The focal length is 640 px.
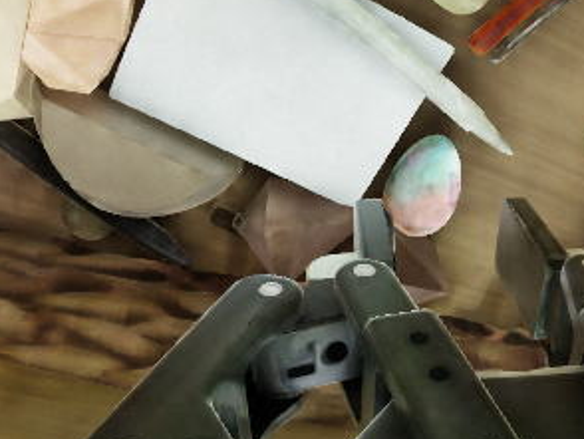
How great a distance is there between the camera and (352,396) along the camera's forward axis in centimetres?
12.3

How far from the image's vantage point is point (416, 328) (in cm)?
9.7

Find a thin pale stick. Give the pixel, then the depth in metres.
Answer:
(396, 58), 0.173 metres

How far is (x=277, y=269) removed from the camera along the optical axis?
0.20 m

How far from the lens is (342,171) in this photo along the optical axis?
200 mm

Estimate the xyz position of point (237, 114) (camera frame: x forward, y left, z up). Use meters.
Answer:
(0.192, 0.017, 0.032)

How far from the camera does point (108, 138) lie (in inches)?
7.07

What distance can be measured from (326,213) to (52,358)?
0.311 ft

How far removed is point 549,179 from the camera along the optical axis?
0.686 feet

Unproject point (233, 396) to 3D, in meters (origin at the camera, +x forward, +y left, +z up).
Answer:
(0.101, 0.010, -0.029)

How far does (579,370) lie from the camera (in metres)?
0.10

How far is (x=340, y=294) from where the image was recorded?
0.12 meters

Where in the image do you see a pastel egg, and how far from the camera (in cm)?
(418, 195), 19.7 cm
